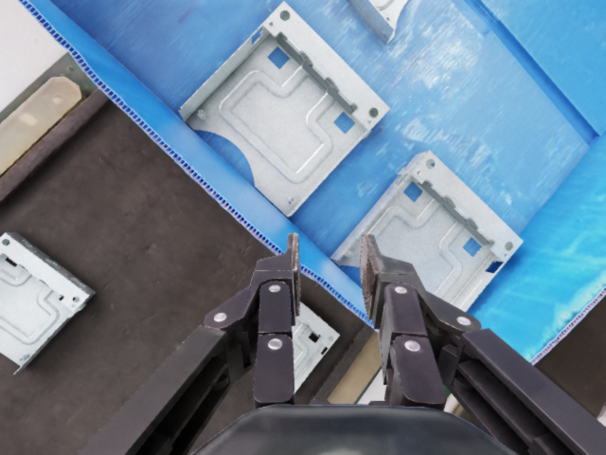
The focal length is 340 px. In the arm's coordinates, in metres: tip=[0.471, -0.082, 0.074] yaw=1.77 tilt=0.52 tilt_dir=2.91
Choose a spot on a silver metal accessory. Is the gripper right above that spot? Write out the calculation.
Silver metal accessory: at (284, 147)
Going straight down, the gripper lands at: (301, 247)
Offset right in the picture ≈ -0.006 m
Offset up in the picture ≈ 0.081 m
Picture right, in the arm's axes = (cos(yaw), sin(yaw)) = (cos(1.77), sin(1.77)) = (-0.198, 0.980)
Picture up, in the arm's axes = (-sin(yaw), cos(yaw)) = (-0.980, -0.198)
Move = offset right × picture right + offset up × picture up = -0.006 × (-0.198, 0.980) + 0.081 × (-0.980, -0.198) = (-0.078, -0.022) m
New position = tip + move = (0.471, -0.082) + (-0.078, -0.022) = (0.393, -0.104) m
Length of the move = √((-0.078)² + (-0.022)²) = 0.081 m
Lined up (within 0.02 m)? 0.081 ≥ 0.02, so no
